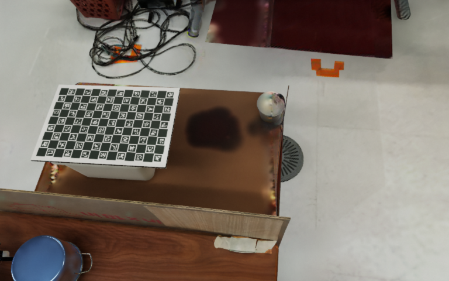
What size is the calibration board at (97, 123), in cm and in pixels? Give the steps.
Physical size ≈ 30.1 cm
Edges: (45, 121), (173, 128)
Size in the image = sqrt((173 - 45)^2 + (128 - 121)^2) = 128 px
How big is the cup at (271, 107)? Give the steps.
Physical size ≈ 8.0 cm
Edges: (267, 91), (276, 121)
Size in the image = sqrt((276 - 267)^2 + (121 - 91)^2) = 31 px
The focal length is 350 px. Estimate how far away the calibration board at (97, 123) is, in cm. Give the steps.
Depth = focal length * physical size / size in the image = 350 * 30.1 / 128 = 82.3 cm
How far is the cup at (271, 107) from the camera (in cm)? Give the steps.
Depth = focal length * physical size / size in the image = 350 * 8.0 / 31 = 90.3 cm
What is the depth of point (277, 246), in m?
0.65
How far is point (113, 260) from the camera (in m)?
0.66
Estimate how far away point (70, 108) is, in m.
0.80
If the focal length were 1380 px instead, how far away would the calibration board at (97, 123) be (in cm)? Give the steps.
Depth = focal length * physical size / size in the image = 1380 * 30.1 / 128 = 324.5 cm
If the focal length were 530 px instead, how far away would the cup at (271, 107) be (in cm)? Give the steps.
Depth = focal length * physical size / size in the image = 530 * 8.0 / 31 = 136.8 cm
